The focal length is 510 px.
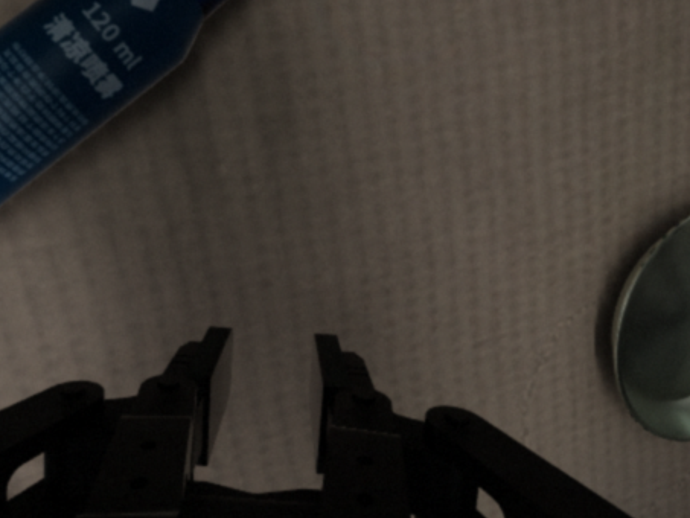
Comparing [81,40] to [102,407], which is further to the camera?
[81,40]

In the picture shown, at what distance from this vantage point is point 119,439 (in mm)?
79

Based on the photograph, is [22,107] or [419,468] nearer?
[419,468]

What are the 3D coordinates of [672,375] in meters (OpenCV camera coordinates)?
(0.189, 0.067, 0.337)

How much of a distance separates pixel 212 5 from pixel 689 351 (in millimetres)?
330

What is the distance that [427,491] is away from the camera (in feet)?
0.35

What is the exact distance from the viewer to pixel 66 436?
3.63 inches

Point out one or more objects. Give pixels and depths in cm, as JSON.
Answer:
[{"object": "blue bottle", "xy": [66, 57], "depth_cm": 13.9}]

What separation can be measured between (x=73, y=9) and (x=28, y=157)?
4.7 cm

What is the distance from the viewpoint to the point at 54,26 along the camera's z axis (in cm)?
13.8

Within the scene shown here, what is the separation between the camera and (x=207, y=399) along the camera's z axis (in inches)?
4.60

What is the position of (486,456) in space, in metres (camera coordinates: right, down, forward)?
(0.024, 0.035, 0.098)

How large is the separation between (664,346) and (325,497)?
1.034ft

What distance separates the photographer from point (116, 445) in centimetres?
7.7

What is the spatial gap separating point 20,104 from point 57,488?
0.351 feet

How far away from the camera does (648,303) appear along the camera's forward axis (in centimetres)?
31.5

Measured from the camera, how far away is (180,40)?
0.16 meters

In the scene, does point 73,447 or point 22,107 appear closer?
point 73,447
